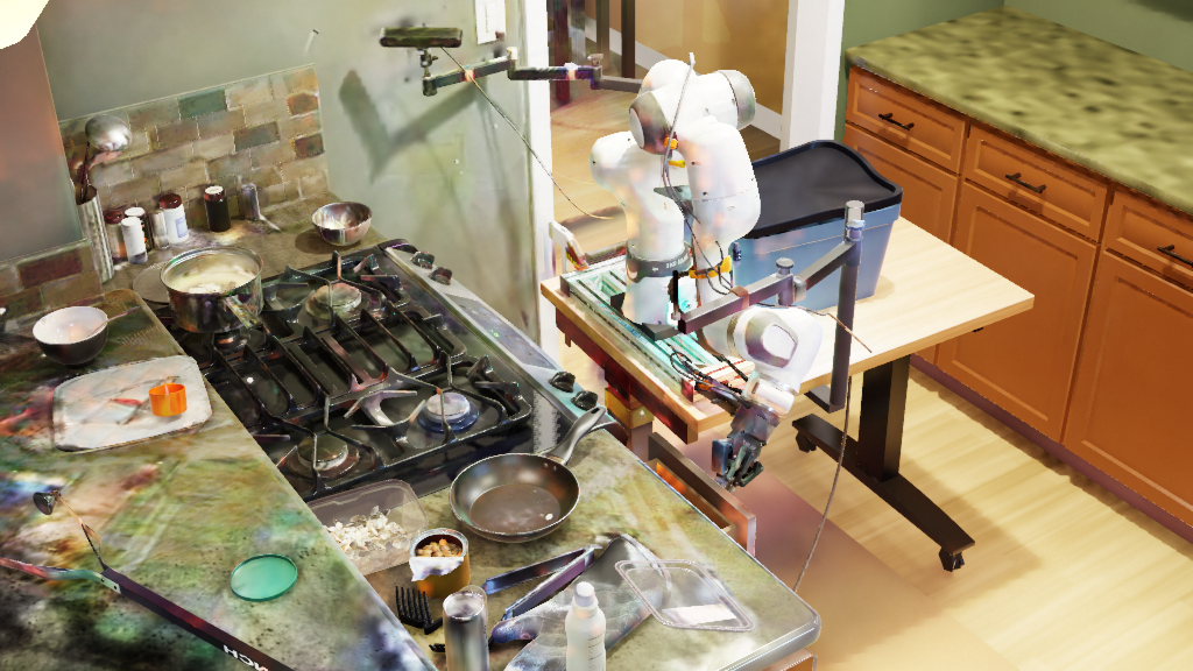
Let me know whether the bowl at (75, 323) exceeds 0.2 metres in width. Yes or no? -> No.
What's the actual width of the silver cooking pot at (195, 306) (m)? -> 0.17
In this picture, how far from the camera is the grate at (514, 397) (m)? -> 2.48
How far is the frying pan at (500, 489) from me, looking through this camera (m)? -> 2.31
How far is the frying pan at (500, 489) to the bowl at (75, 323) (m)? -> 0.74
